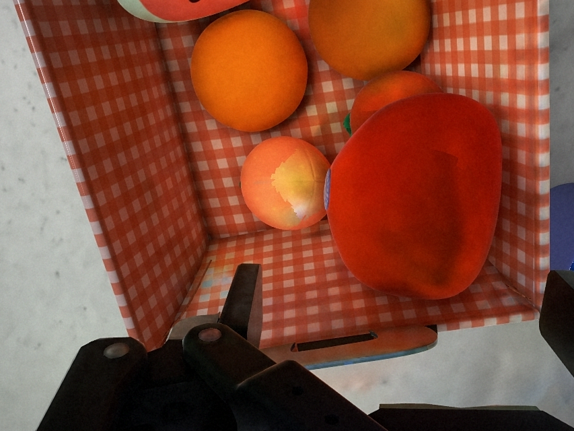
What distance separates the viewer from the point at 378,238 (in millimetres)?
192

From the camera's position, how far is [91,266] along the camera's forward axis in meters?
0.317

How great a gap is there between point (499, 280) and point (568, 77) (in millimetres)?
123

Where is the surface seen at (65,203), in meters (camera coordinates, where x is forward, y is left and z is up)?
(0.304, 0.128, 0.007)

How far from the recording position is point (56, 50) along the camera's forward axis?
189 millimetres

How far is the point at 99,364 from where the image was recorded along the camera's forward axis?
0.102 m

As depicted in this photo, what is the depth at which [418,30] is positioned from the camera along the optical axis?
0.757ft

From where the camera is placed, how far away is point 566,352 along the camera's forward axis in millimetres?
140

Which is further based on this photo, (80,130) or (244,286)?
(80,130)

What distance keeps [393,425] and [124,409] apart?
0.174 feet

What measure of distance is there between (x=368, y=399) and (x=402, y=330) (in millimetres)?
152

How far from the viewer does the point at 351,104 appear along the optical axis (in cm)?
26.8

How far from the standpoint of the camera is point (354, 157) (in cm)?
19.4

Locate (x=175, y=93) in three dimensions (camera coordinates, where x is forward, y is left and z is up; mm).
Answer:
(270, 58, 63)

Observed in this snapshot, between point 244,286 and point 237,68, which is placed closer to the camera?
point 244,286

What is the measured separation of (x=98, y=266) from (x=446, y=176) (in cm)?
22.4
